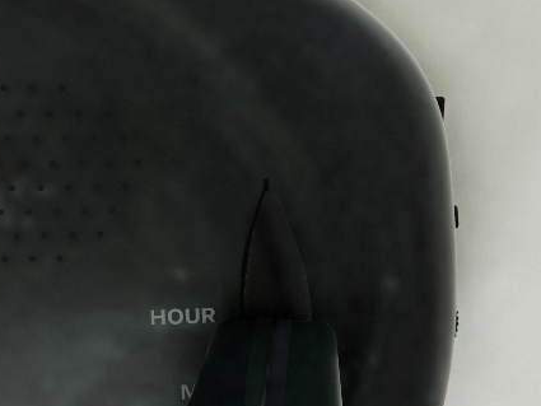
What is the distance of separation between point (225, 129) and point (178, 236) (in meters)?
0.01

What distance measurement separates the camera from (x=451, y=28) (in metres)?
0.11

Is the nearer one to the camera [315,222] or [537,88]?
[315,222]

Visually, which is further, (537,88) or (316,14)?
(537,88)

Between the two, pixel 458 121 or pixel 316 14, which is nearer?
pixel 316 14

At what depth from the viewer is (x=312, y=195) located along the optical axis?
7.1cm

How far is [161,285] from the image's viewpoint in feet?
0.23

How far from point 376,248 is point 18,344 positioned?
0.05 meters

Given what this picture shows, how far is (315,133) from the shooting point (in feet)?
0.23

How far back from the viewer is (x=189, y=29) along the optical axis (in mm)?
66

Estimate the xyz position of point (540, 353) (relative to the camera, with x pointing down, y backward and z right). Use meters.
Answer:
(0.034, -0.122, 0.060)

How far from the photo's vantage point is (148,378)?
0.07 metres

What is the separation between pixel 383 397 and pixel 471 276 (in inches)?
2.06

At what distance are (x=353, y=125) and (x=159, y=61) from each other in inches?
0.95

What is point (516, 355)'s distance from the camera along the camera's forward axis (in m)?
0.12

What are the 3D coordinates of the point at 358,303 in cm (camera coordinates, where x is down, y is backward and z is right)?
(1.3, -7.4, 1.2)

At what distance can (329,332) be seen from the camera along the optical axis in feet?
0.21

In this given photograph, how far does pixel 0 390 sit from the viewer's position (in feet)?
0.24

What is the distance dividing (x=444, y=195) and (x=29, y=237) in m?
0.05

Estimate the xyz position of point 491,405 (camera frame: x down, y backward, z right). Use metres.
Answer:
(0.046, -0.126, 0.051)

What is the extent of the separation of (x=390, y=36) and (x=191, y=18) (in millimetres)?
27
